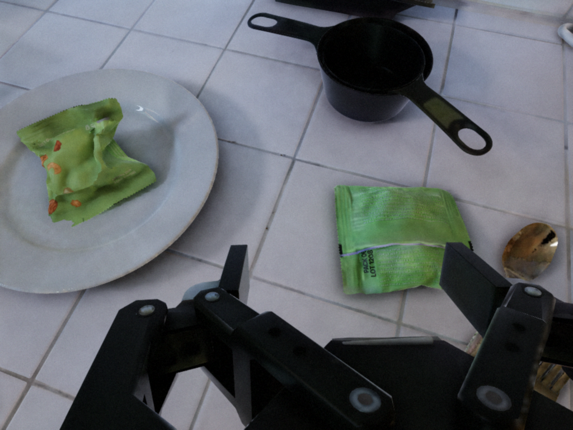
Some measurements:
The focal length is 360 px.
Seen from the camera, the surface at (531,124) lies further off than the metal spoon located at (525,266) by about 6.4 centimeters.
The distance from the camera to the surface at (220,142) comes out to 32.5 centimeters.
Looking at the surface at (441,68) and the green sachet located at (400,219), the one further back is the surface at (441,68).
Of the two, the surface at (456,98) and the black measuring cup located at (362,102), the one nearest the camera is the black measuring cup located at (362,102).
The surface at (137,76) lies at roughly 33.1 centimeters from the camera.
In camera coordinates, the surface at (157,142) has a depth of 31.5 centimeters.
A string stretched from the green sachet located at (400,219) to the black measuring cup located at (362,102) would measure 10.4 centimeters.
